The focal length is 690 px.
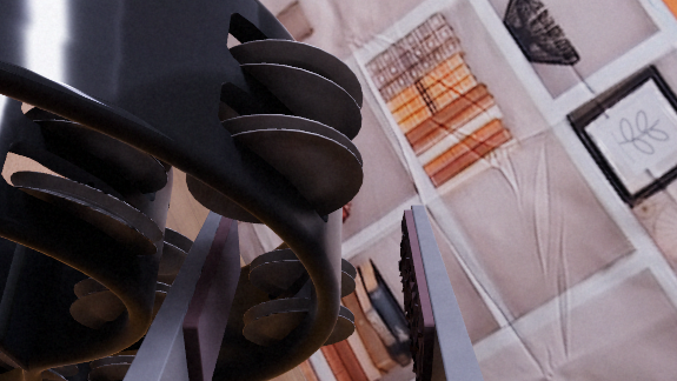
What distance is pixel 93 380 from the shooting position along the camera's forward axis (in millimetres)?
274

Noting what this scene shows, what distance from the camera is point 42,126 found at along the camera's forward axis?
15.9cm

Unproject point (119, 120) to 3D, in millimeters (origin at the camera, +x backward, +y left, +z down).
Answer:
(-109, 34, -11)

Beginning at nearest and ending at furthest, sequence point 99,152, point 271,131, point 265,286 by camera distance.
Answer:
point 271,131 → point 99,152 → point 265,286

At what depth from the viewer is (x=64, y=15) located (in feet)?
0.361

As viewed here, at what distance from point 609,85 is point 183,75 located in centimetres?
68.0

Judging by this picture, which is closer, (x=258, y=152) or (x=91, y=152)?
(x=258, y=152)

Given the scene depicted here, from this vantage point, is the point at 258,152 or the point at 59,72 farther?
the point at 258,152

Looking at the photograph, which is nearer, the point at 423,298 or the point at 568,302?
the point at 423,298

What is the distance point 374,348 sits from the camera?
2.555ft

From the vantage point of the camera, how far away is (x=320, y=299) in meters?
0.171

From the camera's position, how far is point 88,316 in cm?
20.8

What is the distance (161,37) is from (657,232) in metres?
0.668

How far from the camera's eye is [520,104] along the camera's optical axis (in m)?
0.754

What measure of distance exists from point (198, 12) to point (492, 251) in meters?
0.648

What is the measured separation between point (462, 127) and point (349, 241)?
0.606ft

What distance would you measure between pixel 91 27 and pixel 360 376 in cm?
71.2

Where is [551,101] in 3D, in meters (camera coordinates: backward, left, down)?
(-0.741, -0.228, -0.095)

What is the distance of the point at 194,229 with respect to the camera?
796mm

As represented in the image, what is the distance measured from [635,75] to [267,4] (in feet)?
1.490

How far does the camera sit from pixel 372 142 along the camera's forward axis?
814mm

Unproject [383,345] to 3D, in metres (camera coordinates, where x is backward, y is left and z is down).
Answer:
(-0.775, -0.051, 0.175)

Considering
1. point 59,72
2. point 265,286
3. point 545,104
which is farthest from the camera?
point 545,104
